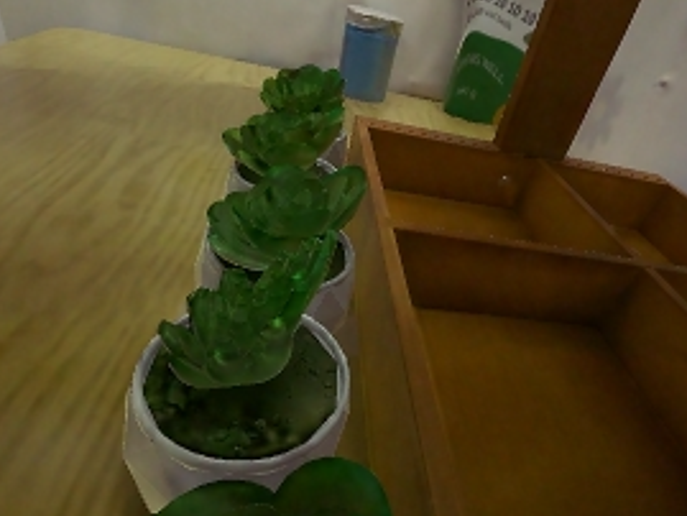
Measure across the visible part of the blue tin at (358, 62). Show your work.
Real size ≈ 5.9 cm
Edge pixels: (340, 59), (390, 69)
Size in pixels = √((390 - 340)² + (69 - 59)²) = 51 px
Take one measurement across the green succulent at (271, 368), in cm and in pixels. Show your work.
Real size ≈ 5.6 cm
Edge pixels: (133, 381), (346, 361)
Size in pixels = √((346 - 133)² + (381 - 361)²) = 214 px
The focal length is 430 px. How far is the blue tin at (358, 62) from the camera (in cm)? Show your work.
Depth = focal length × real size / size in pixels = 430 × 5.9 / 51 = 49.7 cm
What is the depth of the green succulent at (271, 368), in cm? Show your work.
Depth = focal length × real size / size in pixels = 430 × 5.6 / 214 = 11.3 cm
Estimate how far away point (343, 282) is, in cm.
16.1
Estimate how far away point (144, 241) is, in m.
0.222
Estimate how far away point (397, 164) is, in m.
0.307
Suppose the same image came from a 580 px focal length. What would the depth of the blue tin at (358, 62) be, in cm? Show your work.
Depth = focal length × real size / size in pixels = 580 × 5.9 / 51 = 67.1 cm
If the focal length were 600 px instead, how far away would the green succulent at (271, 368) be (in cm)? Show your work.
Depth = focal length × real size / size in pixels = 600 × 5.6 / 214 = 15.7 cm
